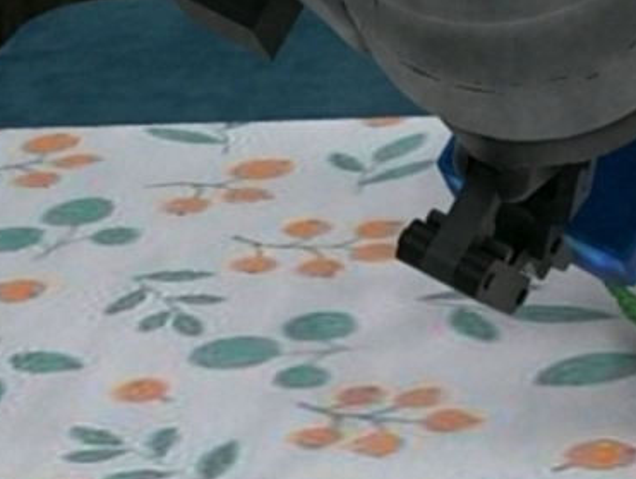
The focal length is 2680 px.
The Euclidean distance from the surface at (287, 157) to the surface at (156, 38) measures 0.22 m.
The surface at (102, 143) lies at roughly 1.27 m from the camera.
The real-world distance between the surface at (223, 6) and the surface at (86, 136) is approximately 0.64 m.
